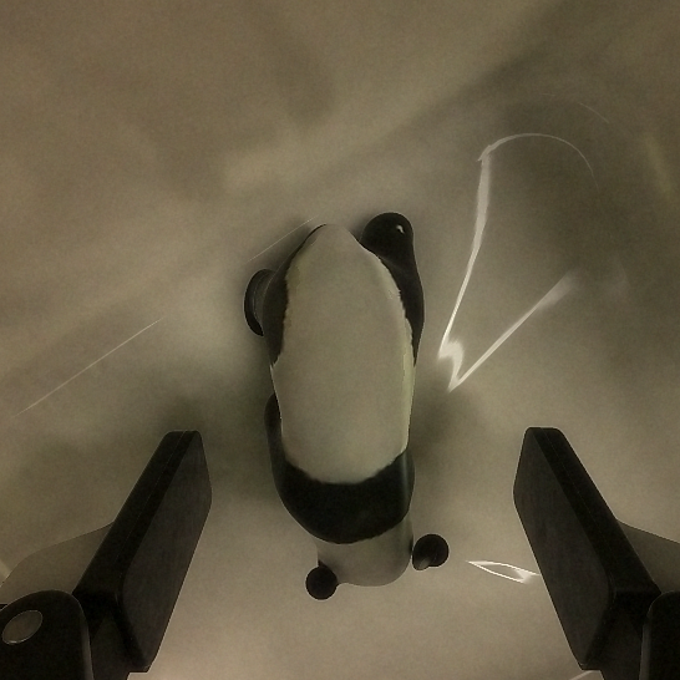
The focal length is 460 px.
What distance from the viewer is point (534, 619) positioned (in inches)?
5.53

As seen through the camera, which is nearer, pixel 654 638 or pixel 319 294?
pixel 654 638

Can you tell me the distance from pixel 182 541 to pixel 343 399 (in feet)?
0.14

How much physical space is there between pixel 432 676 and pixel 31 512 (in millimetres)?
135

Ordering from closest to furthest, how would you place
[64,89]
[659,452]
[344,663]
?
[64,89], [659,452], [344,663]

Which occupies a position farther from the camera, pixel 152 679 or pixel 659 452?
pixel 152 679

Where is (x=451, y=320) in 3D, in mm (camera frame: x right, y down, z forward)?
(29, -5, 120)

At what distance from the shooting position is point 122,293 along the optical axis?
0.10 m

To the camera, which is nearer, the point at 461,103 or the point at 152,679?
the point at 461,103

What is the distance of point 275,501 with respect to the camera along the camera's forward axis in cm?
13.5

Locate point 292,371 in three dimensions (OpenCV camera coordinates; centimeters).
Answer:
(-0.9, 0.6, 8.7)

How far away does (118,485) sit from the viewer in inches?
5.33

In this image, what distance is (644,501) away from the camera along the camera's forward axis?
130mm

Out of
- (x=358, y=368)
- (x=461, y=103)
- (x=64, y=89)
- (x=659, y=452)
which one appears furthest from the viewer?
(x=659, y=452)

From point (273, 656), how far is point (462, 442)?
94mm

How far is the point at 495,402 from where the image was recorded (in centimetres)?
12.5

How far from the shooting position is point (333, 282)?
0.09 meters

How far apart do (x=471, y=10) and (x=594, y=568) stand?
8.0 cm

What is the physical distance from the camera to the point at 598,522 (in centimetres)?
7.1

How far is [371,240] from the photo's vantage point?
0.10 m

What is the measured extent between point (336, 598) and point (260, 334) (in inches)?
3.40

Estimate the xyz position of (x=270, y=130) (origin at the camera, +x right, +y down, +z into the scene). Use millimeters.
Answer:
(-9, -28, 63)

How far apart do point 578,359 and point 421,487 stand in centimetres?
5.6
